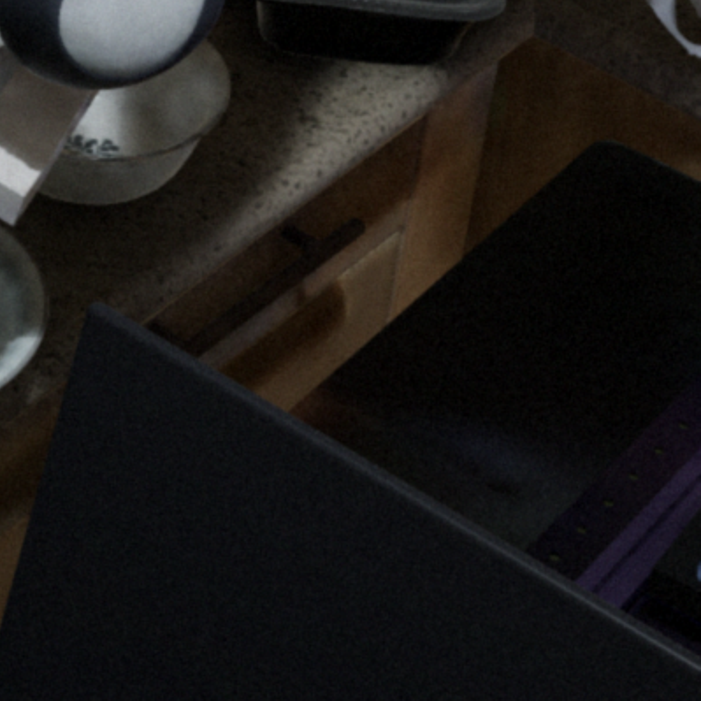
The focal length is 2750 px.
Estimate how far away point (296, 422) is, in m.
0.935
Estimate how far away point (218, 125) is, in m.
1.593
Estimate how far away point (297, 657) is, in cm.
95.4
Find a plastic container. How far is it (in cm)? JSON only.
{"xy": [354, 27], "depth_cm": 162.2}
